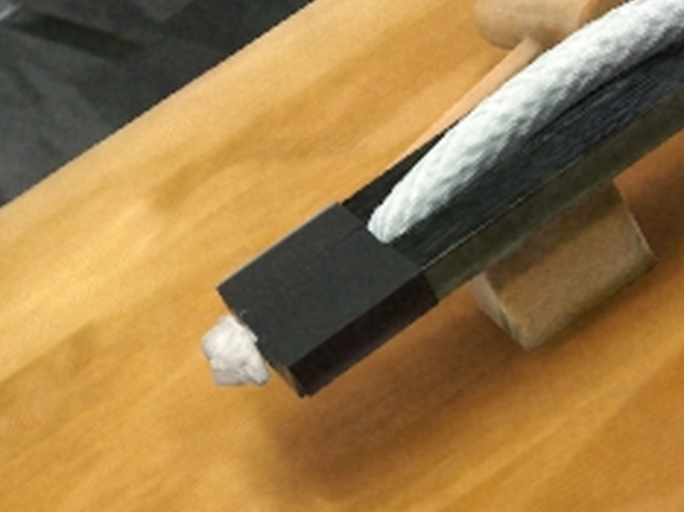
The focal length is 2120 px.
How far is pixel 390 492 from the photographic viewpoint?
2.111 feet

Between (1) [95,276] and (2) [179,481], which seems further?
(1) [95,276]

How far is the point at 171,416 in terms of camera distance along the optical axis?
737mm

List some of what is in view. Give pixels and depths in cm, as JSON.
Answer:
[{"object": "black channel rail", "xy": [320, 308], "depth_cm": 63.4}, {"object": "white rope", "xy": [606, 42], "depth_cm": 65.0}]

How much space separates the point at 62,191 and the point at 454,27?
190mm

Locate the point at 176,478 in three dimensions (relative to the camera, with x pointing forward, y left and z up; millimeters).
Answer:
(704, 55, -74)

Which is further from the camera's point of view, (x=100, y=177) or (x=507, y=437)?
(x=100, y=177)

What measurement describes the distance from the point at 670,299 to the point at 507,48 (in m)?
0.187

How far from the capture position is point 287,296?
2.127ft

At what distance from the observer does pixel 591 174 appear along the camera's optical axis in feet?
2.081

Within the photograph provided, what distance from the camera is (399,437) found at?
0.664 meters

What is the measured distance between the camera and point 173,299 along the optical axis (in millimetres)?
803

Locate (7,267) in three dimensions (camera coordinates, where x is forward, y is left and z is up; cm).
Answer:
(89.5, 14.2, -0.5)

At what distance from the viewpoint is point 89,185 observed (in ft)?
3.025

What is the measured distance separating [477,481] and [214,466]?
0.108 m

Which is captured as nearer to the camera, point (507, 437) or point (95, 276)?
point (507, 437)

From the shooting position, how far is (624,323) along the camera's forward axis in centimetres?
65.6

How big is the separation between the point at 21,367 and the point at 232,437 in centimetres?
14.1
